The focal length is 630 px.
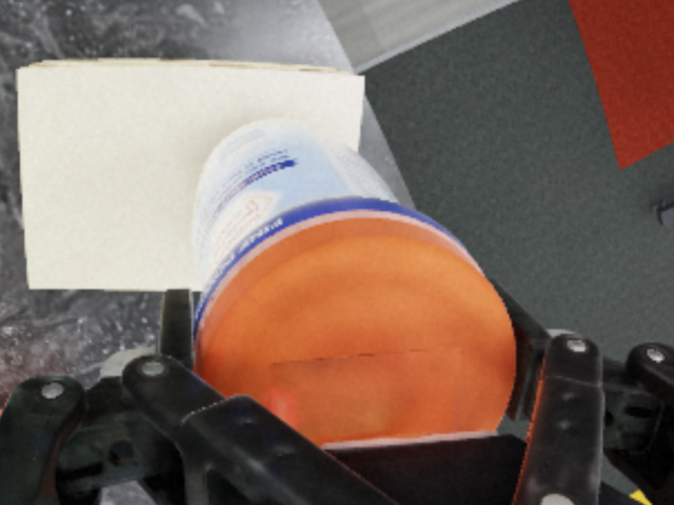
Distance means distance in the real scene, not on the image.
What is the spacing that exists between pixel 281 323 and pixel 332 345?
1.2 centimetres

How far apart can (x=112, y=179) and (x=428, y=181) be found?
47.16 inches

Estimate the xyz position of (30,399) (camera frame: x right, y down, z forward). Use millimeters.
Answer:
(-53, 25, 99)

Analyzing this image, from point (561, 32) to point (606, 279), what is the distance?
65.6cm

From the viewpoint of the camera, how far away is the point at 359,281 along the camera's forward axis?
0.123m

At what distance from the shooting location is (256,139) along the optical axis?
8.78 inches

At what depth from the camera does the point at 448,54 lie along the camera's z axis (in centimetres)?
133.8

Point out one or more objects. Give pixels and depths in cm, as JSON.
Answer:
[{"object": "blue canister", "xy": [334, 181], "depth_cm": 17.3}]

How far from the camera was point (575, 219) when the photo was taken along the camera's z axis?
154.6 cm

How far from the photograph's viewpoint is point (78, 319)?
1.187 feet

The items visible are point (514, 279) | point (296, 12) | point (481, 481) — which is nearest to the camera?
point (481, 481)

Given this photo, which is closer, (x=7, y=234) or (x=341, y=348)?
(x=341, y=348)

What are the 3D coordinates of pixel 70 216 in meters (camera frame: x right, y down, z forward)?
(-0.126, -0.019, 0.284)

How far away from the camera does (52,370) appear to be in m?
0.370

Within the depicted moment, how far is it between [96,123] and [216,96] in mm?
56

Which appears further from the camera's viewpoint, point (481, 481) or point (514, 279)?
point (514, 279)

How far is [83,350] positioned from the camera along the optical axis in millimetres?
370

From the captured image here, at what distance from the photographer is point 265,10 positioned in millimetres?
323
